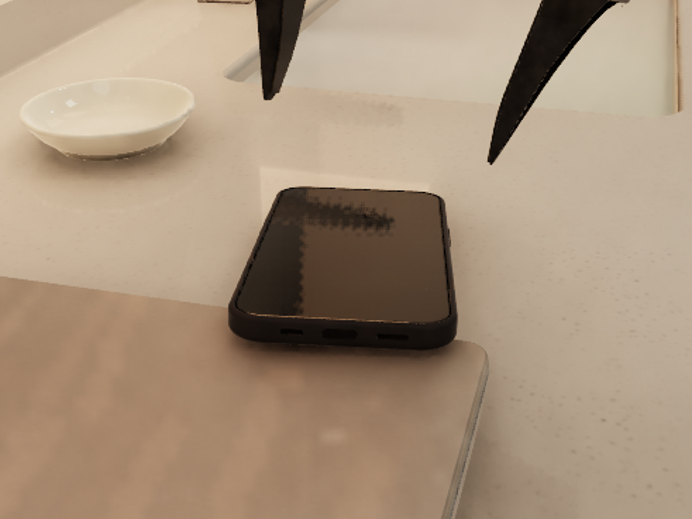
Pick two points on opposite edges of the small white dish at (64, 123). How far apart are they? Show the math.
Actual size ≈ 9.3 cm
Edges: (19, 119), (185, 119)
Size in the image = 185 - 19 = 166 px
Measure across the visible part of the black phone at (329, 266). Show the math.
Actual size ≈ 8.0 cm
Edges: (246, 263), (452, 272)
Size in the image = sqrt((452 - 246)^2 + (272 - 263)^2) = 206 px
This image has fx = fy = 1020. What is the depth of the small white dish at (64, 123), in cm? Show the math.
Distance = focal length * actual size / size in the image = 1020 * 9.3 / 166 = 57.1 cm
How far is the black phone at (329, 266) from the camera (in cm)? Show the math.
Distance = focal length * actual size / size in the image = 1020 * 8.0 / 206 = 39.6 cm
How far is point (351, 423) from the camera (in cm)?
31.8
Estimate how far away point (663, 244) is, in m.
0.476
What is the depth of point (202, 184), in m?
0.546
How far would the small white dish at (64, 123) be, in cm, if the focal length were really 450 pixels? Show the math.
Distance = focal length * actual size / size in the image = 450 * 9.3 / 166 = 25.2 cm
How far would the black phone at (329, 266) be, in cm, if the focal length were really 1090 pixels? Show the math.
Distance = focal length * actual size / size in the image = 1090 * 8.0 / 206 = 42.3 cm
